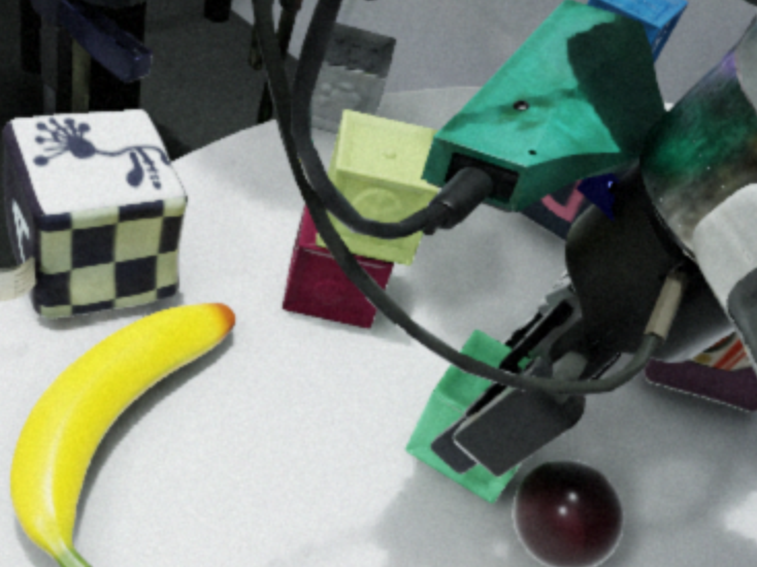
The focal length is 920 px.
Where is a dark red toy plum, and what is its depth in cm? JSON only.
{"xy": [588, 520], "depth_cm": 42.7}
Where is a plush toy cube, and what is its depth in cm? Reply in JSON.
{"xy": [87, 190], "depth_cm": 46.5}
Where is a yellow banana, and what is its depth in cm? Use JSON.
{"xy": [44, 454], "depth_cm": 41.7}
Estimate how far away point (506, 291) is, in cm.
58.9
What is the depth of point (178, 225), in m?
0.49
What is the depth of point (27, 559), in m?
0.42
